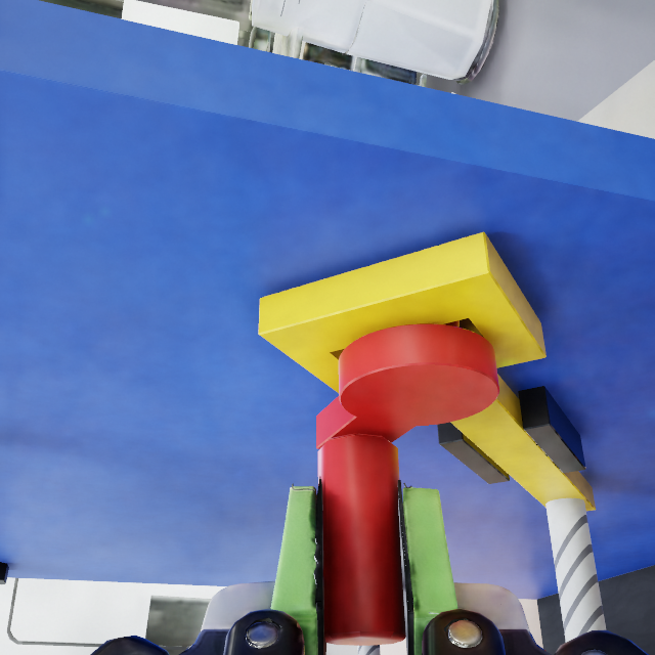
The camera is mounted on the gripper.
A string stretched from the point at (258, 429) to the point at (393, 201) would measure 10.5 cm.
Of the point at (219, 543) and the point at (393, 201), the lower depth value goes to the point at (393, 201).
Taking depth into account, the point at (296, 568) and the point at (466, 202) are 6.9 cm apart.
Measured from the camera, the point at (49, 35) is 9.9 cm away.
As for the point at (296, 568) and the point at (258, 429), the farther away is the point at (258, 429).
